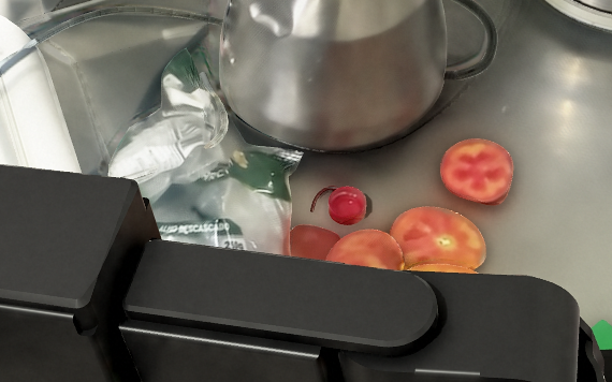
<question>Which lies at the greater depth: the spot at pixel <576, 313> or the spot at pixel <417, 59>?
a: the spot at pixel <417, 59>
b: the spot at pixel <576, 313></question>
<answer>a: the spot at pixel <417, 59></answer>
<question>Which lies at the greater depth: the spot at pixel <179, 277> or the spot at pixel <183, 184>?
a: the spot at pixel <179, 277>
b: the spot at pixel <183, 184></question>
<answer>b: the spot at pixel <183, 184></answer>
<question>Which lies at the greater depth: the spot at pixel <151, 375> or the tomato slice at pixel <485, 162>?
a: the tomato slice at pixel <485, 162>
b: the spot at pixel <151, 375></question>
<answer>a: the tomato slice at pixel <485, 162></answer>
